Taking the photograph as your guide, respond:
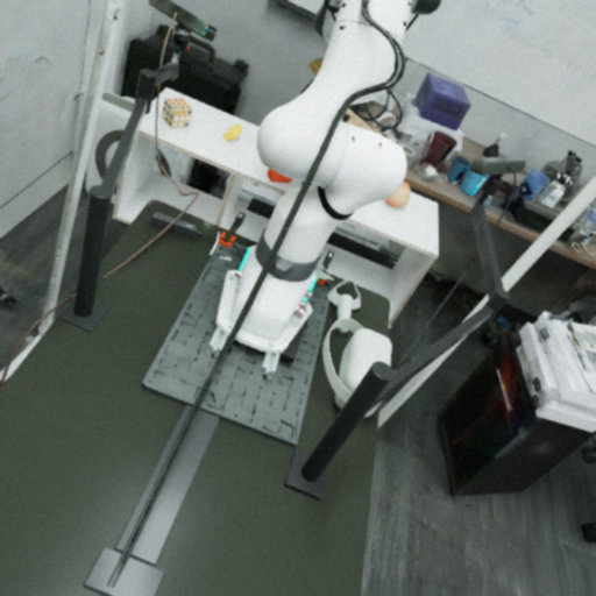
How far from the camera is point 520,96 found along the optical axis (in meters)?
2.44

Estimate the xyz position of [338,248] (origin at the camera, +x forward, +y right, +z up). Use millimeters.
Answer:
(2008, 139, 172)

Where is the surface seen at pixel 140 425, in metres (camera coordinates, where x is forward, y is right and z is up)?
(0.906, -0.247, -0.199)

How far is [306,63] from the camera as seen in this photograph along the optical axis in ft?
8.35

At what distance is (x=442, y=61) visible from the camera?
7.934 ft

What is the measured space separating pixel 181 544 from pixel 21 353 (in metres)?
1.30

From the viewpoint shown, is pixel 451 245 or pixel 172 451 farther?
pixel 451 245

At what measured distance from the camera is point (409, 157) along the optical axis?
2.09 meters

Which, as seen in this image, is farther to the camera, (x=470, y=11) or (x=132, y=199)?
(x=470, y=11)

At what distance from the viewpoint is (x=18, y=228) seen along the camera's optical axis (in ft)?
7.55

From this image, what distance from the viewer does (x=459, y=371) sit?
2.63m

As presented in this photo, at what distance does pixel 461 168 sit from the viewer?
211.2 cm

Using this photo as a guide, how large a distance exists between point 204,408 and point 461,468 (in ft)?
4.69

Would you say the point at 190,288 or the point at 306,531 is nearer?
the point at 306,531

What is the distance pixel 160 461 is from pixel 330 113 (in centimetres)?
58.5

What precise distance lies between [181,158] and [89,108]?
0.97 meters

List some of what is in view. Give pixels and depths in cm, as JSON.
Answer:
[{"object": "controller", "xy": [347, 305], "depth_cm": 124.9}, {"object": "flat carton", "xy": [587, 419], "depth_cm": 177.8}, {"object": "black box", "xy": [495, 448], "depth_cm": 194.0}, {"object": "headset", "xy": [368, 341], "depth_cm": 108.9}, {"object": "purple box", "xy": [432, 92], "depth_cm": 208.0}, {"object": "black hub", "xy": [181, 227], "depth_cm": 124.7}]

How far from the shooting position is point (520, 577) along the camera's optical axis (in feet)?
6.47
